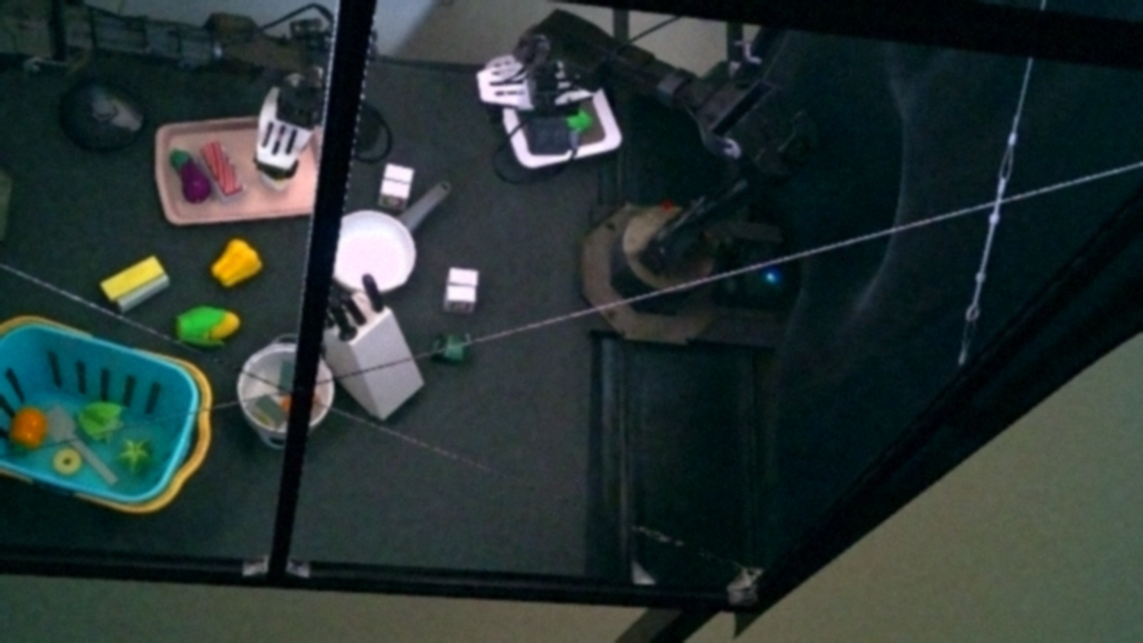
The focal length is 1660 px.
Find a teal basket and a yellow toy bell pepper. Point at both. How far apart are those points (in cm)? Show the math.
Teal basket: at (33, 365), depth ≈ 199.3 cm
Yellow toy bell pepper: at (240, 267), depth ≈ 211.5 cm
Difference in the image plane ≈ 25.5 cm
Depth difference = 211.5 - 199.3 = 12.2 cm
Straight-line distance = √(difference in the image plane² + depth difference²) = √(25.5² + 12.2²) = 28.3 cm
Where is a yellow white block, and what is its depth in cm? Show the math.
Location: (140, 270)
Edge pixels: (105, 292), (160, 265)
Size in the image = √((160 - 105)² + (292 - 265)²) = 61 px
Actual size ≈ 7.6 cm
Distance = focal length × actual size / size in the image = 1660 × 7.6 / 61 = 206.8 cm
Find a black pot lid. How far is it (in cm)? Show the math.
Location: (93, 106)
Edge pixels: (55, 116), (148, 116)
Size in the image = 148 - 55 = 93 px
Actual size ≈ 11.8 cm
Distance = focal length × actual size / size in the image = 1660 × 11.8 / 93 = 210.6 cm
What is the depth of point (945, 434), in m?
1.599
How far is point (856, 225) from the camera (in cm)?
208.4
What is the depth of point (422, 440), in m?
2.117
